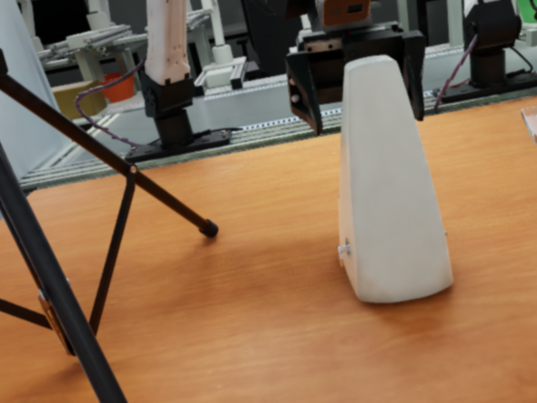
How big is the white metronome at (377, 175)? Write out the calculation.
Physical span: about 20.2 cm
Endpoints: (352, 61), (405, 300)
Apparent span = sqrt((405 - 352)^2 + (300 - 61)^2) = 245 px
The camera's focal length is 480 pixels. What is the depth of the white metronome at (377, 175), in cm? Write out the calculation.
Depth = focal length * physical span / apparent span = 480 * 20.2 / 245 = 39.6 cm
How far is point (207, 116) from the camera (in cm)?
115.9
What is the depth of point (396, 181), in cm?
38.9
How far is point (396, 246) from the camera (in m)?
0.399
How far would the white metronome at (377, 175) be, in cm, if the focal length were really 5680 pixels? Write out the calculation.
Depth = focal length * physical span / apparent span = 5680 * 20.2 / 245 = 468.3 cm
